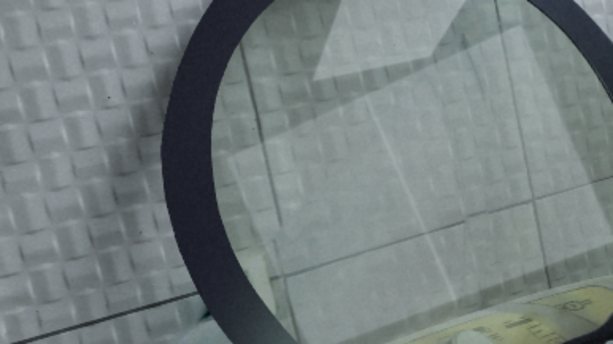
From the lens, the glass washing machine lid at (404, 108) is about 56.8 centimeters away.
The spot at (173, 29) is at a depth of 56.7 centimeters.
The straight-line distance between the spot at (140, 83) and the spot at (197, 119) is 10.9 centimeters.
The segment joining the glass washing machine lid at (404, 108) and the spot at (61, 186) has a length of 37.2 centimeters.
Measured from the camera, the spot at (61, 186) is 51.2 centimeters away.
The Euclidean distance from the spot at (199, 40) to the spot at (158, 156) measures 13.3 centimeters.
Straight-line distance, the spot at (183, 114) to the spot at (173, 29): 13.6 centimeters.
